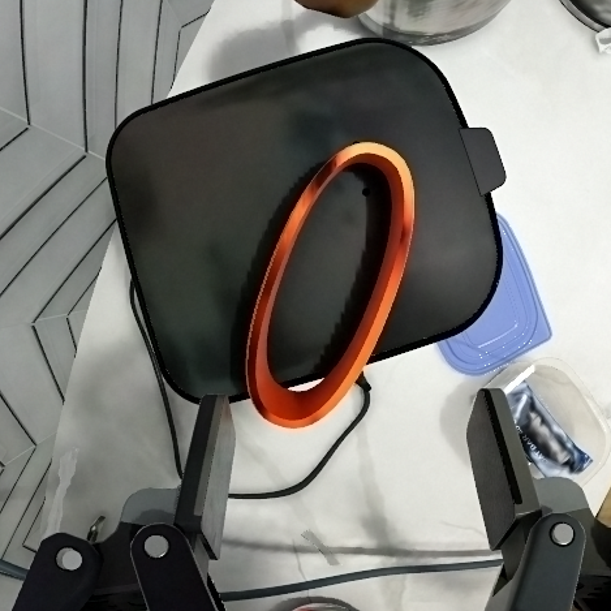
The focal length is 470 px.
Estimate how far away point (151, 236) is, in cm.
19.4
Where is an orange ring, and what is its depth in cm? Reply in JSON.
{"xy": [331, 392], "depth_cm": 16.8}
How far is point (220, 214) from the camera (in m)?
0.192
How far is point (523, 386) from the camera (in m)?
0.416
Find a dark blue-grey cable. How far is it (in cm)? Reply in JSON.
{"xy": [317, 582], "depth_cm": 34.0}
